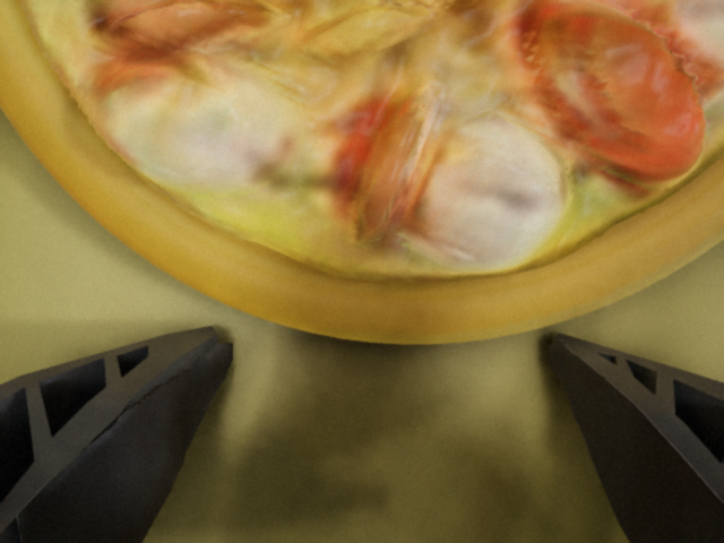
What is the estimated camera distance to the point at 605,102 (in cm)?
9.5

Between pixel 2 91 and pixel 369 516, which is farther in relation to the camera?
pixel 369 516

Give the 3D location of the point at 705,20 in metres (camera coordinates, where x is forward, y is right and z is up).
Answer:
(0.093, 0.050, 0.037)

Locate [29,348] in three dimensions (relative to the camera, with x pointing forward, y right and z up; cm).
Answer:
(13.5, -7.0, -1.6)

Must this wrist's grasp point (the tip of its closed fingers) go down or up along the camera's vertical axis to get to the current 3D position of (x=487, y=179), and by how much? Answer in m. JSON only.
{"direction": "up", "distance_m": 0.030}

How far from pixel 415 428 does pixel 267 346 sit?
0.035 meters

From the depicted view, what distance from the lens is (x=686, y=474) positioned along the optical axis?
71 millimetres

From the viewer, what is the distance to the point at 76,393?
101 millimetres

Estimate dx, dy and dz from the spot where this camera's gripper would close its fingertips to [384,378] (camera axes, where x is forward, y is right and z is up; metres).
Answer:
(0.006, 0.000, -0.006)

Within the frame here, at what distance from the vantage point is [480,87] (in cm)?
10.7

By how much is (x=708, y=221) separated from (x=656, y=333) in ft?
0.101

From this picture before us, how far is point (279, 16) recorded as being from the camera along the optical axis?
10.5 cm

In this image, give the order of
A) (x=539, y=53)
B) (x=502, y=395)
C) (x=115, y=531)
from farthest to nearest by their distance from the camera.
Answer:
1. (x=502, y=395)
2. (x=539, y=53)
3. (x=115, y=531)

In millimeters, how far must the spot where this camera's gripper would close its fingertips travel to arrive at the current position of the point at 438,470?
29

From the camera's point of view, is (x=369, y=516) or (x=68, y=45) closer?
(x=68, y=45)

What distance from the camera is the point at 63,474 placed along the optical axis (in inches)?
2.84

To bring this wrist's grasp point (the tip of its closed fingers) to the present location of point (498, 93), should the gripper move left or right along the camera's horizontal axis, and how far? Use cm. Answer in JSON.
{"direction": "right", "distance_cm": 1.8}

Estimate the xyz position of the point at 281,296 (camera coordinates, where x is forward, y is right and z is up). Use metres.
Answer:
(0.118, -0.015, -0.005)

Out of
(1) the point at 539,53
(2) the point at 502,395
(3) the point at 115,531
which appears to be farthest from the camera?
(2) the point at 502,395

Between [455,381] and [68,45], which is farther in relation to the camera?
[455,381]

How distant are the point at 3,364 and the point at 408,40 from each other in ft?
0.348

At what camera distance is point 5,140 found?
0.440ft

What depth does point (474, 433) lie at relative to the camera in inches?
5.26

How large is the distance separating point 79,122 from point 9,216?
0.110 feet

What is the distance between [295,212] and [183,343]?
31 millimetres

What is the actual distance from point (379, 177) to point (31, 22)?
0.225 ft

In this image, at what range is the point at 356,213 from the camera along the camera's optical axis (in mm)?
111
